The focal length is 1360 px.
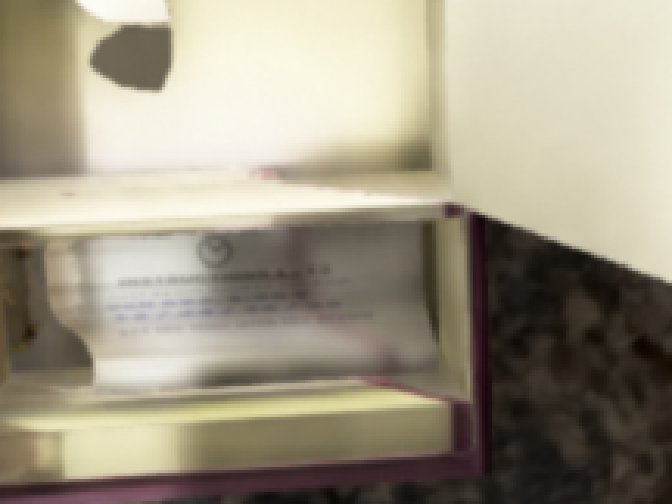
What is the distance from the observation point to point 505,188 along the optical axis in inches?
8.86

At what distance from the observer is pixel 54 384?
0.938ft

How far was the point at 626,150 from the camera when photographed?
0.19 m

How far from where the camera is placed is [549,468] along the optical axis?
1.018 feet

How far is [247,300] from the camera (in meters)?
0.29

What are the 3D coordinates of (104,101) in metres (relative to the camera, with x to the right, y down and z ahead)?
(-0.048, -0.031, 0.286)

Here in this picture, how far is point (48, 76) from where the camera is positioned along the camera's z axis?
284 mm

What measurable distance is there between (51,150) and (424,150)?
7.8 centimetres

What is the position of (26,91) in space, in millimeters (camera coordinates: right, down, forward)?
(-64, -33, 284)

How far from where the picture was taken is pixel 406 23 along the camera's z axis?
0.937 ft

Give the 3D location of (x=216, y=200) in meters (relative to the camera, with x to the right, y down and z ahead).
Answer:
(-0.023, -0.010, 0.267)

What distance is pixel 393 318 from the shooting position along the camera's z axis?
28.5cm

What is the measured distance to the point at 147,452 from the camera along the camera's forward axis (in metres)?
0.26
